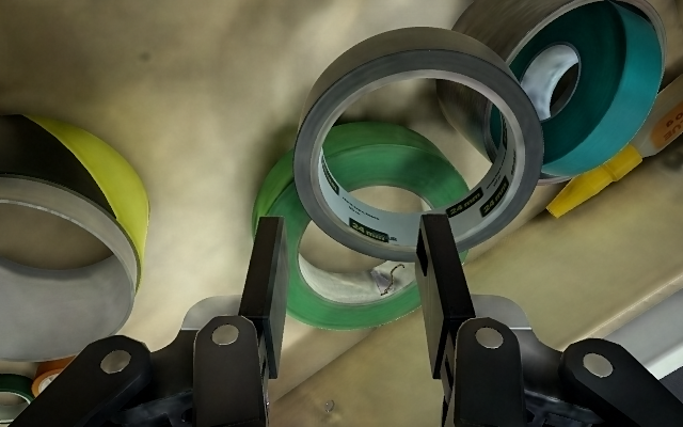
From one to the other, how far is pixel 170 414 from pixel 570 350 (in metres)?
0.08

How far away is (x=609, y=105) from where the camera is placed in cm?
17.2

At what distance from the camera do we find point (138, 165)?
220 millimetres

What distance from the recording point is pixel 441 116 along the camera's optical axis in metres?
0.24

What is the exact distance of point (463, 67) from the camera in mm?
158

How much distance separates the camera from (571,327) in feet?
0.81

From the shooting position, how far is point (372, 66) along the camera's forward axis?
158 millimetres

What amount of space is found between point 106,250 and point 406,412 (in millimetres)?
185

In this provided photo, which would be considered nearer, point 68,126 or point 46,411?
point 46,411

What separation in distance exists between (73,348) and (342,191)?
13.0 cm

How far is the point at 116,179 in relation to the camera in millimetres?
198

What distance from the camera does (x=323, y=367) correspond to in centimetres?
33.3

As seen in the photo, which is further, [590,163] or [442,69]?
[590,163]

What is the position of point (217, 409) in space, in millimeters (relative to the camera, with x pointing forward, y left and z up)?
(79, 21, -32)

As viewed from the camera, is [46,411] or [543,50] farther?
[543,50]

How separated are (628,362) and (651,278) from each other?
0.588 feet

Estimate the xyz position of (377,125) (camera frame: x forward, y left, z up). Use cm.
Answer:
(23.0, -1.7, 4.2)
